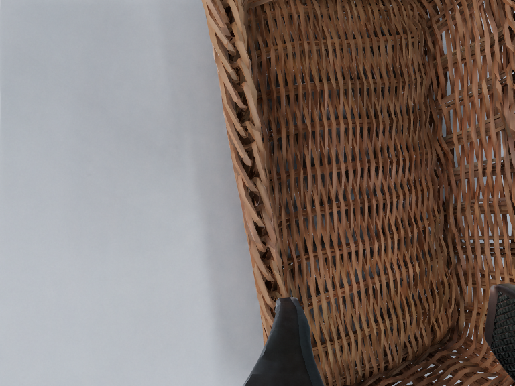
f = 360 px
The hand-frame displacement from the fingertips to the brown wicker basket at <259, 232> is forty-two millimetres to the left, nine millimetres up and fifty millimetres forward.
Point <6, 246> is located one hundred eighty millimetres from the end effector's fingertips.
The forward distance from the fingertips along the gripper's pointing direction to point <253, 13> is one hundred twenty millimetres.
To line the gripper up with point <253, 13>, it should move forty-three millimetres to the left and one hundred twelve millimetres up.
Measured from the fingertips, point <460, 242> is one hundred fifty-nine millimetres away.
